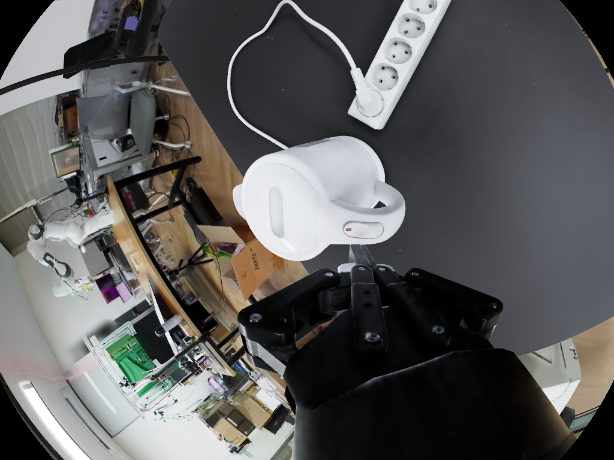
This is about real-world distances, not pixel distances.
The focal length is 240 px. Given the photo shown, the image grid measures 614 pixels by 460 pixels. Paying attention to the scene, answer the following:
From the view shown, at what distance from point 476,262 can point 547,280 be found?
0.148m

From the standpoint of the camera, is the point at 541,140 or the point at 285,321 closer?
the point at 285,321

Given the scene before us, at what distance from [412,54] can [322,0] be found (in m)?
0.197

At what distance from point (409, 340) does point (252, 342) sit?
0.200 ft

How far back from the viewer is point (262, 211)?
25.3cm

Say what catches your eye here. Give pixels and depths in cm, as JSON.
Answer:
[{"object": "white power strip", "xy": [409, 35], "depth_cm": 21.4}, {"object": "white power cord", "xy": [243, 121], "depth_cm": 43.8}, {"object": "white electric kettle", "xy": [289, 217], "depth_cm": 23.6}]

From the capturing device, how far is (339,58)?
29.7 centimetres

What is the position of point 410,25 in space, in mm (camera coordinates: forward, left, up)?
(205, -136, 269)

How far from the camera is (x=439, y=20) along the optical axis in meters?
0.183

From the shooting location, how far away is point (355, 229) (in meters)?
0.212

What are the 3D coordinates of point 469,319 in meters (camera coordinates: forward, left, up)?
(0.083, -0.073, -0.040)

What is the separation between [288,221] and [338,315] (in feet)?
0.513

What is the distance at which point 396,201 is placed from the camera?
243 millimetres

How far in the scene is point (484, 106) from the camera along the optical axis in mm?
221

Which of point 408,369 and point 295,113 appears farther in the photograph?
point 295,113

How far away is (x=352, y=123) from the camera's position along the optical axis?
13.26 inches

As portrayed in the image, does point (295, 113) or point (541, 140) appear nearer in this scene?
point (541, 140)

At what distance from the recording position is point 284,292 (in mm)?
103
